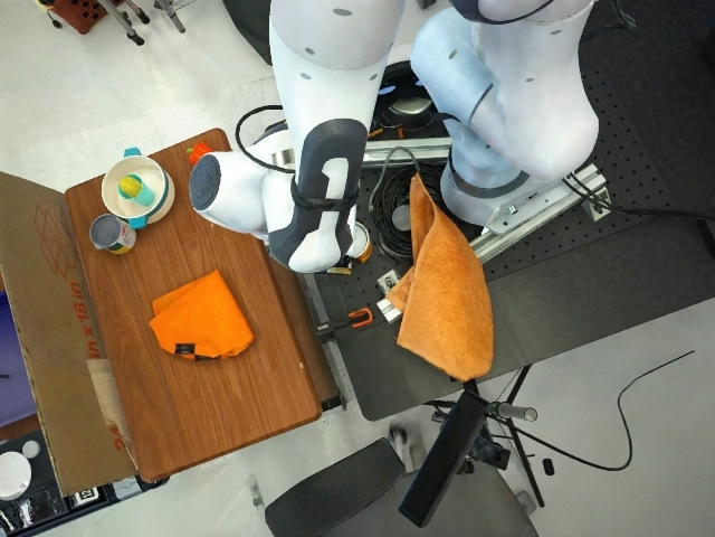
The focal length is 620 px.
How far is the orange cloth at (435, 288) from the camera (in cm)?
102.0
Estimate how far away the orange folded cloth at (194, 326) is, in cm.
111.5
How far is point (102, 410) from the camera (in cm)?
111.9
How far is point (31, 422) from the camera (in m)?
1.285
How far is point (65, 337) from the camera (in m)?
1.115
